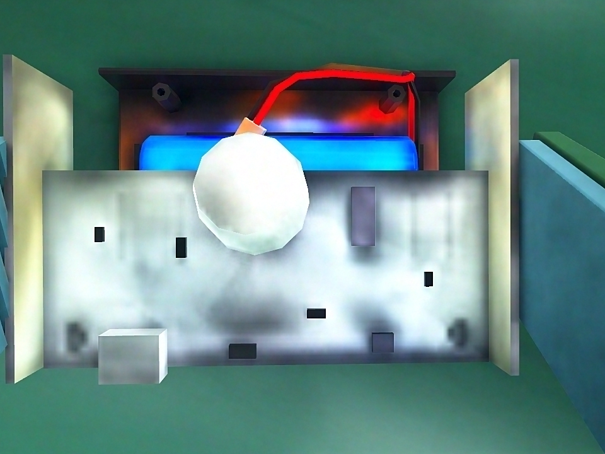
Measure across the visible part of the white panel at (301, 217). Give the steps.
Real size ≈ 7.1 cm
Opposite edges: (7, 219), (518, 217)
Size in the image = √((518 - 7)² + (219 - 217)²) = 511 px
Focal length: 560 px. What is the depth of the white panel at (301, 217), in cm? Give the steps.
Depth = focal length × real size / size in the image = 560 × 7.1 / 511 = 7.8 cm
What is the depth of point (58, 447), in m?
0.151
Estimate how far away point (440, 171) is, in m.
0.085
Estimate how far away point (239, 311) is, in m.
0.084
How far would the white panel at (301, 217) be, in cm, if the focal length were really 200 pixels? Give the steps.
Depth = focal length × real size / size in the image = 200 × 7.1 / 511 = 2.8 cm
